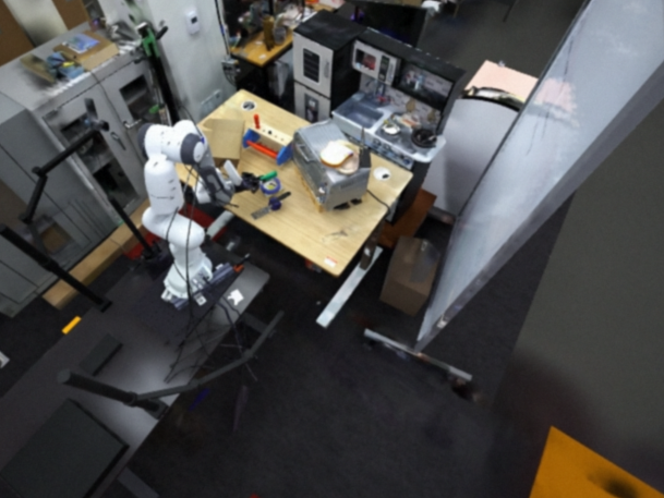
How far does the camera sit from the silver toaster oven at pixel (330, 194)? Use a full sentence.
The range from the camera to the silver toaster oven at pixel (330, 194) is 5.5 ft.

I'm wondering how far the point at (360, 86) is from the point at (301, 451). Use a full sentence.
The direct distance between the point at (301, 451) and the point at (360, 86) works out to 7.2 ft.

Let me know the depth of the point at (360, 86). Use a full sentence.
The range from the camera to the point at (360, 86) is 7.6 ft.

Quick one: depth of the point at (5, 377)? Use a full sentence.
The camera sees the point at (5, 377) at a depth of 6.9 ft.

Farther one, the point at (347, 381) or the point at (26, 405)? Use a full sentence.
Of the two, the point at (347, 381) and the point at (26, 405), the farther is the point at (347, 381).

